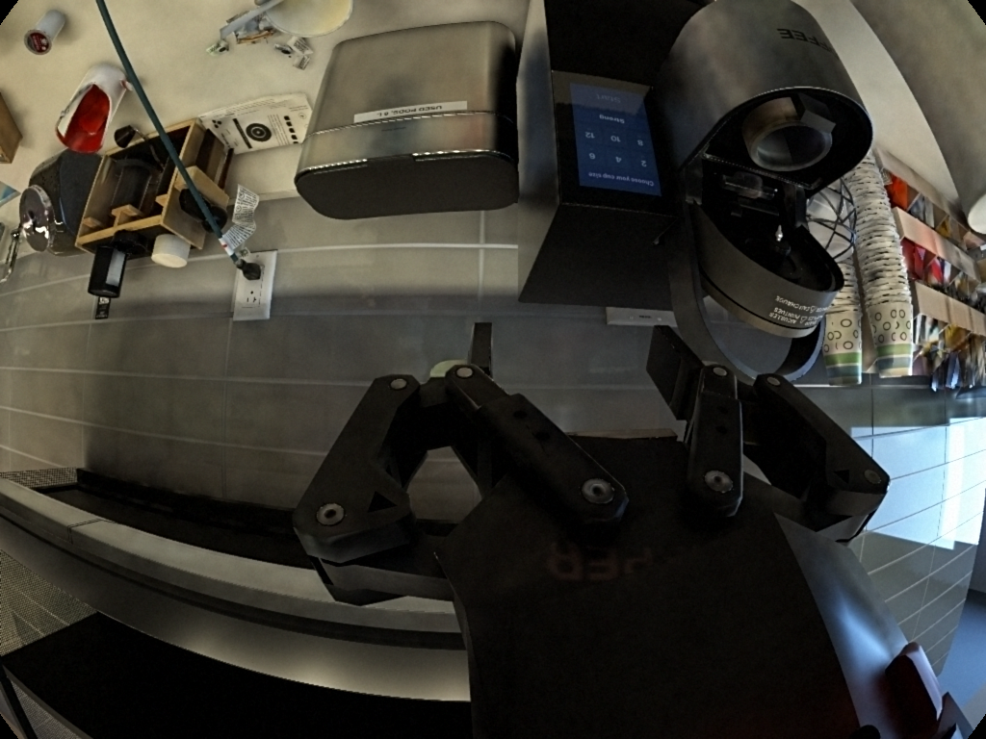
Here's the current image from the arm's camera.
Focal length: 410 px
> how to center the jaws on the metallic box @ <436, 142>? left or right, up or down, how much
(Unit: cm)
Pointing the fingers straight at the metallic box @ <436, 142> calls for a shift of 8 centimetres left and 9 centimetres up.
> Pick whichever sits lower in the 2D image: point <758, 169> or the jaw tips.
The jaw tips are lower in the 2D image.
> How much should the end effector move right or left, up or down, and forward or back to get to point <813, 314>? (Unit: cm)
The arm brings its fingertips to point <813, 314> by translating the gripper 16 centimetres right, 1 centimetre up and 3 centimetres forward.
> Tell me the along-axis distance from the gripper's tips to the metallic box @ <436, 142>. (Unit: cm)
The forward offset of the metallic box @ <436, 142> from the gripper's fingertips along the gripper's axis is 26 centimetres.
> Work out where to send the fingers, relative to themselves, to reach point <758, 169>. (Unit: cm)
The hand-frame displacement from the fingertips to point <758, 169> is 15 centimetres right, 8 centimetres up and 10 centimetres forward.
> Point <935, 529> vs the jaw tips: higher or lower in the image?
Point <935, 529> is lower in the image.
